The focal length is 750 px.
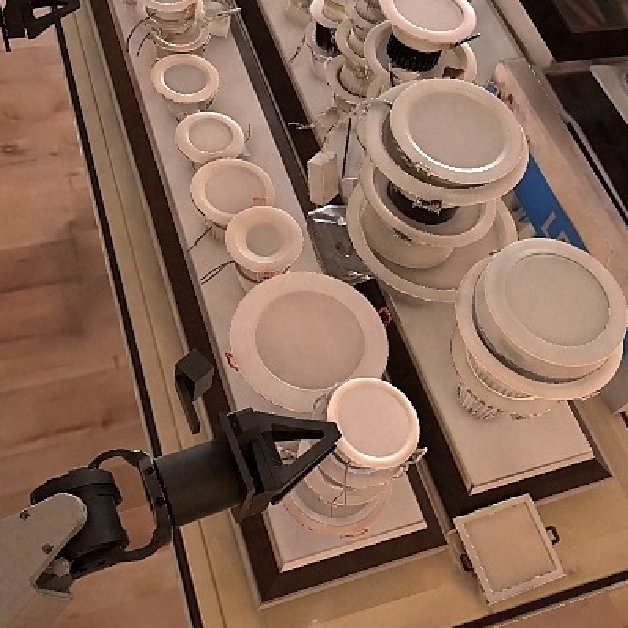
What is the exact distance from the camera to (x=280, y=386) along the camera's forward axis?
774mm

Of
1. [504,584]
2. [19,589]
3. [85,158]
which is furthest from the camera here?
[85,158]

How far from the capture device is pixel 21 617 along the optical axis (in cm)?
50.2

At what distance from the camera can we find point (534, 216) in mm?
1128

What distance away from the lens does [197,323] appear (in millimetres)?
950

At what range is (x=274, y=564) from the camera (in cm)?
81.0

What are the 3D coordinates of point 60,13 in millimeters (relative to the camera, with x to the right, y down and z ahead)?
(-319, -378, 941)

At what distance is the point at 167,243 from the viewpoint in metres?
1.011

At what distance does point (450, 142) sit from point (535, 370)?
24.8 cm

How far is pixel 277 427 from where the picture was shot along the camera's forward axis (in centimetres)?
61.3

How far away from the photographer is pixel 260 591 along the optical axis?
0.812 meters

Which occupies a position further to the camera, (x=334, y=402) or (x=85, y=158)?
(x=85, y=158)

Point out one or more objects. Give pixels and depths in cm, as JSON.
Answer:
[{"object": "big flat white downlight", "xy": [299, 314], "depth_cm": 82.4}]

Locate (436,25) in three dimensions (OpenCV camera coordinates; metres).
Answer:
(0.141, -0.331, 0.872)

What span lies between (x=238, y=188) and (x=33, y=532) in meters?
0.554

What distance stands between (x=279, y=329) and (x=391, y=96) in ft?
0.926

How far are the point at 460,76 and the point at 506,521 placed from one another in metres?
0.518

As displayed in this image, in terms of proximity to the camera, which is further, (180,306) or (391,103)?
(180,306)
